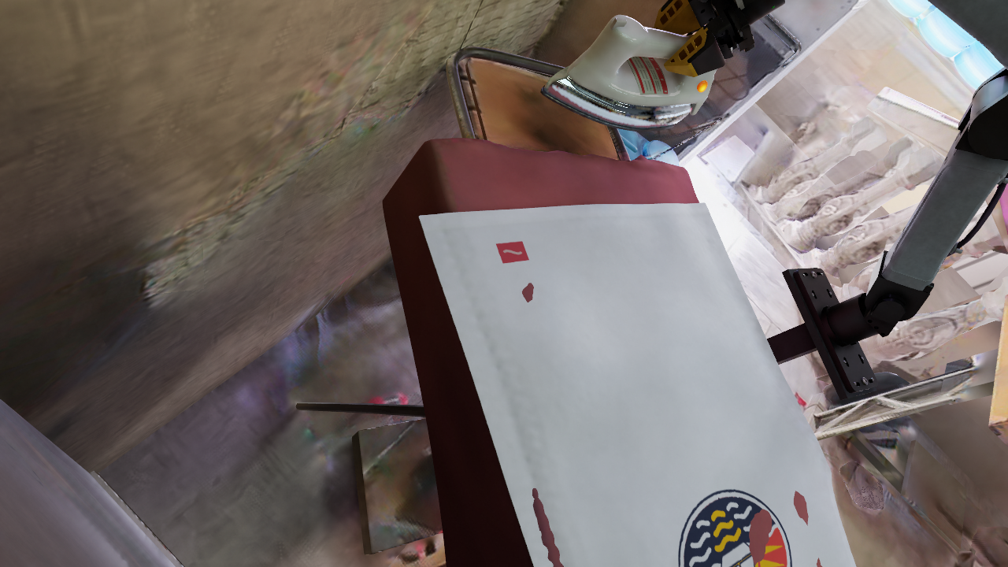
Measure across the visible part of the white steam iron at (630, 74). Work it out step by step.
Actual size ~ 12.7 cm
Edge pixels: (615, 128), (644, 26)
Apparent size = sqrt((644 - 615)**2 + (128 - 26)**2) = 106 px
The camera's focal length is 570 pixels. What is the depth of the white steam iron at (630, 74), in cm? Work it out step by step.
Depth = focal length * actual size / apparent size = 570 * 12.7 / 106 = 68.3 cm
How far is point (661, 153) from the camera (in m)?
1.592
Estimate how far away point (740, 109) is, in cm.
167.4
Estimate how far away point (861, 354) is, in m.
0.872
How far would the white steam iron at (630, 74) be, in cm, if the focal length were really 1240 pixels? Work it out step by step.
Depth = focal length * actual size / apparent size = 1240 * 12.7 / 106 = 148.6 cm
